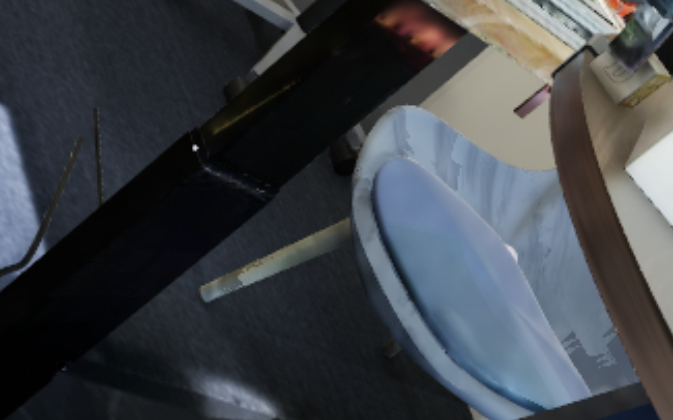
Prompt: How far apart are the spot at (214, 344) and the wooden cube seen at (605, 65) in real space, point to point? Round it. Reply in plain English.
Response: My estimate is 6 ft.

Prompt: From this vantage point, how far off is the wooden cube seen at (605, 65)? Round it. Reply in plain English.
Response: The depth is 3 ft.

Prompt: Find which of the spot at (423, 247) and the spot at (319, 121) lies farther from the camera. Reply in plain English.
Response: It's the spot at (423, 247).

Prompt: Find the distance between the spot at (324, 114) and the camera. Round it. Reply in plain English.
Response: That's 5 ft.

